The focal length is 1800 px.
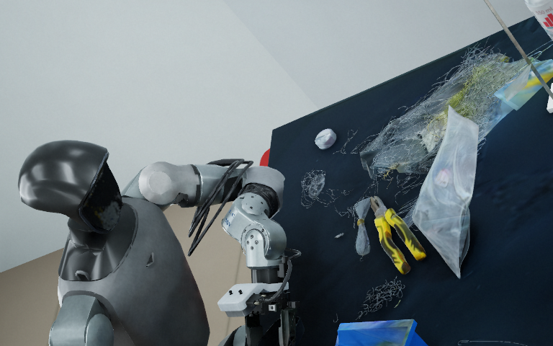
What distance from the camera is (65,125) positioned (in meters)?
4.508

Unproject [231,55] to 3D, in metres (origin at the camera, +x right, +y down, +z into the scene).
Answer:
(-0.107, -0.279, 4.264)

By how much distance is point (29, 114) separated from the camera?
4497 millimetres

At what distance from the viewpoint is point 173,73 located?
14.208 ft

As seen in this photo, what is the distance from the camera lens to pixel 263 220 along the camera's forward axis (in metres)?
2.724

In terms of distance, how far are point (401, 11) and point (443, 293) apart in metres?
1.522

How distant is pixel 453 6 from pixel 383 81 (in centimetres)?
29.1

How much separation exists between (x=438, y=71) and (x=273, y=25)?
46.54 inches

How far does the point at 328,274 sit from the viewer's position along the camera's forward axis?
9.417 ft

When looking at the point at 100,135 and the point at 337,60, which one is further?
the point at 100,135

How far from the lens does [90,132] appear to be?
4516 millimetres

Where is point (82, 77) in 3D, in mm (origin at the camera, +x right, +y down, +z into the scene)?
(-473, -232, 4378)

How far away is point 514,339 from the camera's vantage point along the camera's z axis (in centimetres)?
253.5

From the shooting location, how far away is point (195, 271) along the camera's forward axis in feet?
14.543

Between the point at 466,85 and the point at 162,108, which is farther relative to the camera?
the point at 162,108

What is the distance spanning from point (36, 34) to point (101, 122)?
0.314m

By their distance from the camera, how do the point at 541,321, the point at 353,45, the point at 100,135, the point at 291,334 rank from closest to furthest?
1. the point at 541,321
2. the point at 291,334
3. the point at 353,45
4. the point at 100,135
